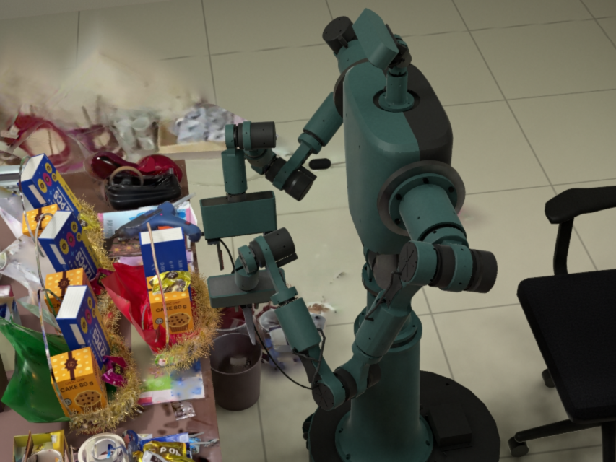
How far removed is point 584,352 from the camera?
2.663 metres

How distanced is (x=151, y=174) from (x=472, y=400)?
1040mm

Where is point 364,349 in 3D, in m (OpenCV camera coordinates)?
(0.101, 0.214, 1.897)

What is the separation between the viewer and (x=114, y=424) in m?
2.106

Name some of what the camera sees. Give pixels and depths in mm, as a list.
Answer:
- black chair (598, 352): 2662 mm
- yellow wrapped sweet (178, 280): 2214 mm

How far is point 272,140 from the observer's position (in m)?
2.077

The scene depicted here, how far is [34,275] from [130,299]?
0.763 ft

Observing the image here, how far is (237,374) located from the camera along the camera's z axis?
3011mm

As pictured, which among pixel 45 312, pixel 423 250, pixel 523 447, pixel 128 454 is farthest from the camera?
pixel 523 447

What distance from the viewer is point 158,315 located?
2.223 m

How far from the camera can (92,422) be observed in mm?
2076

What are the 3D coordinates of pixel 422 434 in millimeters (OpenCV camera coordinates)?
(289, 515, 2669)

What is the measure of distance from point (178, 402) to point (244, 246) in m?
0.450

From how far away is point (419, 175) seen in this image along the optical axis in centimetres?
191.7

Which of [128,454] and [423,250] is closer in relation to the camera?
[423,250]

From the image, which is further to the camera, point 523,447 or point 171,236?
point 523,447

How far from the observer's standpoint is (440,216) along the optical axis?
1.851 m

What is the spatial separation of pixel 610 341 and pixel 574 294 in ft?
0.614
